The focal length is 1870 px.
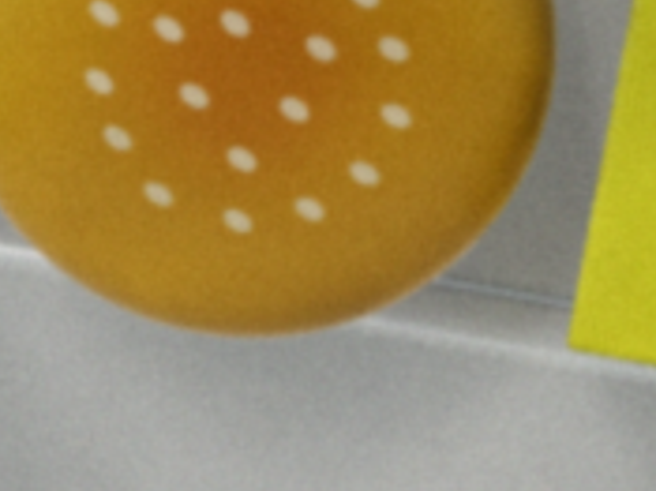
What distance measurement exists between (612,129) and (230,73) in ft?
0.14

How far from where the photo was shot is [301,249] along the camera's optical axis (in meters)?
0.22

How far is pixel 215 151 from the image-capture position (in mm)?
212

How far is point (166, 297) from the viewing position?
0.735 feet

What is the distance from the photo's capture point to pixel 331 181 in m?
0.21

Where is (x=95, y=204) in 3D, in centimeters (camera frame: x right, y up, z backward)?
(-2.6, 0.5, -21.9)

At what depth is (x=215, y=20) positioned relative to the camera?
0.679 ft

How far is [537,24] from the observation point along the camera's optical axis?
0.21 meters

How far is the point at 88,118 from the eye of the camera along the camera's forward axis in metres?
0.21

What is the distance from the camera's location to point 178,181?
0.705 ft

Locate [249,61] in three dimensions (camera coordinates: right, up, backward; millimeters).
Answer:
(-9, 20, -208)

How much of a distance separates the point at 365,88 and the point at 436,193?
15 mm

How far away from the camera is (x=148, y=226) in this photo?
0.22m

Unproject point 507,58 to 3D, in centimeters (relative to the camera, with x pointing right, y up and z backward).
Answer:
(2.0, 2.1, -20.7)
